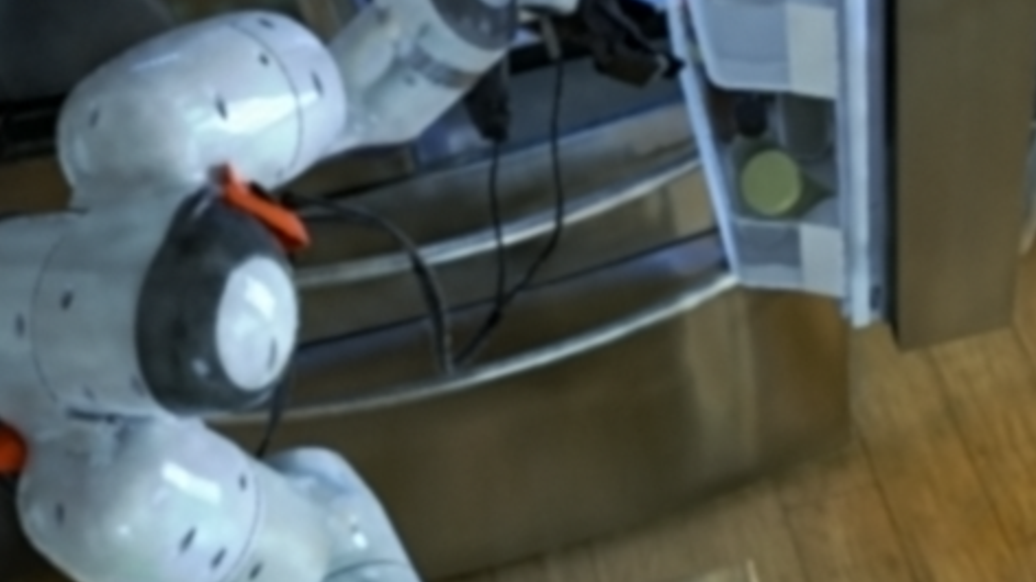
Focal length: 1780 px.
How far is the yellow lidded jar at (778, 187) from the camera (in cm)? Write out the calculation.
Actual size: about 6.6 cm
Opposite edges: (747, 164), (809, 209)
Size in pixels = sqrt((809 - 747)^2 + (209 - 164)^2) = 77 px
Depth = focal length * actual size / size in pixels = 1780 * 6.6 / 77 = 152.6 cm
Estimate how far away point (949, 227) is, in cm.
145.9
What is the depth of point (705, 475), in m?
2.407
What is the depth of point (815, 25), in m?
1.295
